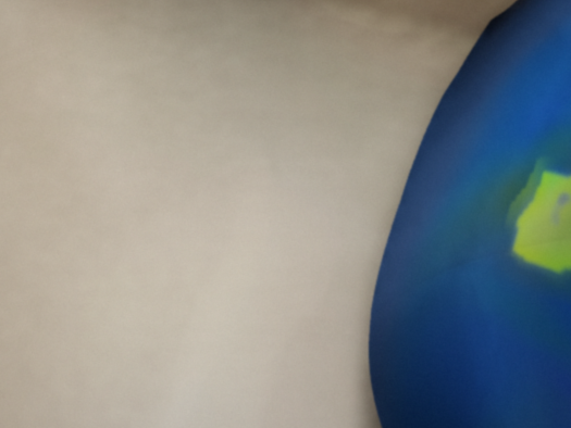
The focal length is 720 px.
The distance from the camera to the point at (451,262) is thirty-one centimetres.
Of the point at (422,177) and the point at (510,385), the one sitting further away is the point at (422,177).
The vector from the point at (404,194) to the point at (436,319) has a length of ten centimetres.
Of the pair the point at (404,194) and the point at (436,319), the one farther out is the point at (404,194).
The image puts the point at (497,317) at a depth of twenty-nine centimetres.
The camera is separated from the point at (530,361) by twenty-eight centimetres.
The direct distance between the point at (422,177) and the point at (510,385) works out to fourteen centimetres.
